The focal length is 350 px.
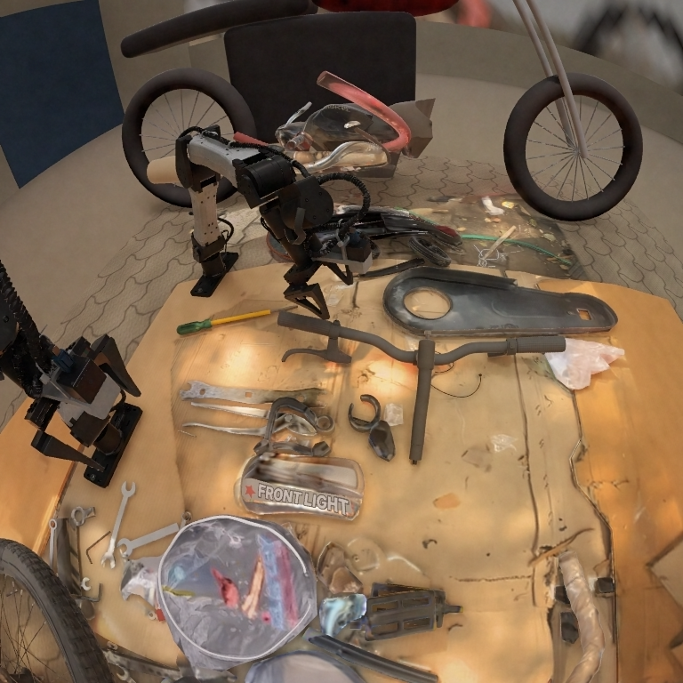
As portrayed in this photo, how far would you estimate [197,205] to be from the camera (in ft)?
2.318

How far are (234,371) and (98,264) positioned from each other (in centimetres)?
88.1

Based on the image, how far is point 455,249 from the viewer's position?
97.3 centimetres

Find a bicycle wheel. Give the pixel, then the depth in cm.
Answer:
[66,612], 29.6 cm

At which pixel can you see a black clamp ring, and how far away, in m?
[383, 431], 0.603 m

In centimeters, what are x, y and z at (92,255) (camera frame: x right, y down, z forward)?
(-103.9, -35.7, 115.3)

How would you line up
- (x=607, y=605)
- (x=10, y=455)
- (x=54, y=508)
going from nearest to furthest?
(x=607, y=605) → (x=54, y=508) → (x=10, y=455)

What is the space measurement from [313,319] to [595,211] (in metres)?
1.195

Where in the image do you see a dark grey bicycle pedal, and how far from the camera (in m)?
[416,611], 0.381 m

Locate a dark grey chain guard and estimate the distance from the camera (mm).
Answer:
[484, 306], 799 mm

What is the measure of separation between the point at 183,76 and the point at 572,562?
162.2cm

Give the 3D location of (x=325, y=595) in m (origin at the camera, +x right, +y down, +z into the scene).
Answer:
(-0.024, 0.398, 0.442)

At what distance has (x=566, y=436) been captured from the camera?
1.900ft

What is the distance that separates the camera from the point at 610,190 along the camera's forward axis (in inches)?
38.06

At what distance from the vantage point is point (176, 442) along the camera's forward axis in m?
0.625

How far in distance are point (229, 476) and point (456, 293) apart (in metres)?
0.664

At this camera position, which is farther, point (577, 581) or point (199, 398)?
point (199, 398)

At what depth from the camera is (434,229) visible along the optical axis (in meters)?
0.981

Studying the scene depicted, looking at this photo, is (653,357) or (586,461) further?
(653,357)

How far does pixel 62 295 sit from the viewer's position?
39.17 inches

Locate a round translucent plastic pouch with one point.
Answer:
(258,603)

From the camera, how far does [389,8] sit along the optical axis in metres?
0.696
